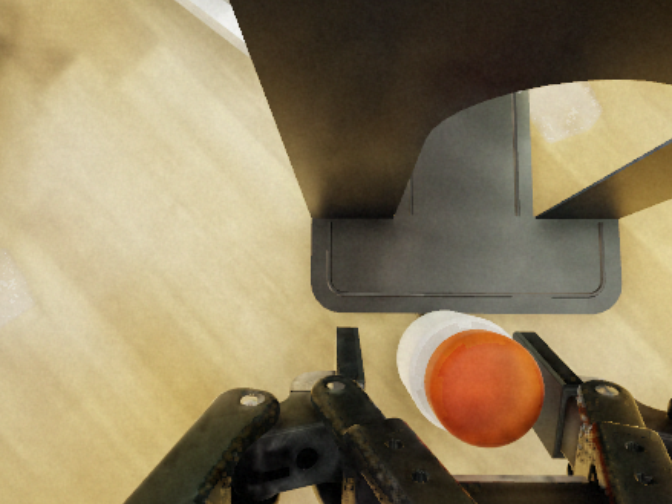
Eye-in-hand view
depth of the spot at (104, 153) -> 204 millimetres
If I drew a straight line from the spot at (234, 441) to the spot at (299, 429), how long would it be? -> 18 millimetres
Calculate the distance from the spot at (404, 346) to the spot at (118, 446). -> 114 millimetres
